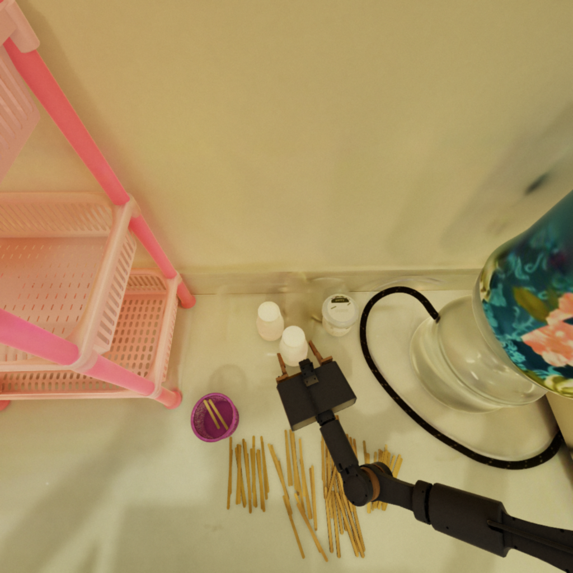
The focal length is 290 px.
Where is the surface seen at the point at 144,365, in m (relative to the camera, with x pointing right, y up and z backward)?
(-0.326, -0.181, -0.667)

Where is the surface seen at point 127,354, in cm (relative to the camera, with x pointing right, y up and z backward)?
(-37.1, -15.8, -67.6)

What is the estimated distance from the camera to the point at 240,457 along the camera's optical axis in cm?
62.9

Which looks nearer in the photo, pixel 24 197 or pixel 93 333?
pixel 93 333

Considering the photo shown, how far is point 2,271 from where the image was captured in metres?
0.498

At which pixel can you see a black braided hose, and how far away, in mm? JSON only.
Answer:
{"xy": [507, 465], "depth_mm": 619}

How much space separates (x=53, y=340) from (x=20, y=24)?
309 mm

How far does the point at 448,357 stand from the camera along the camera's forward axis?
1.908 ft

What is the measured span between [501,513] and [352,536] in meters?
0.304

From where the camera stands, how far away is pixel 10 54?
28.6 centimetres

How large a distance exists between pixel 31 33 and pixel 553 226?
60.1cm

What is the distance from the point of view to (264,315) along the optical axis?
670 millimetres

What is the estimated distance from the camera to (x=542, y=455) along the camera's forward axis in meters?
0.629

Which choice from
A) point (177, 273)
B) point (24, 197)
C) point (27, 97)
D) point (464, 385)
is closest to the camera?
point (27, 97)

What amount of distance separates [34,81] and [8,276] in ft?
1.120

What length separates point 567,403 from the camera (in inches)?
24.68

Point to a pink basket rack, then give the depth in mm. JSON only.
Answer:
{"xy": [87, 334], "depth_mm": 366}

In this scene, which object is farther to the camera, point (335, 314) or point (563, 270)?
point (335, 314)

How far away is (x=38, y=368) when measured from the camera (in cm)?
35.4
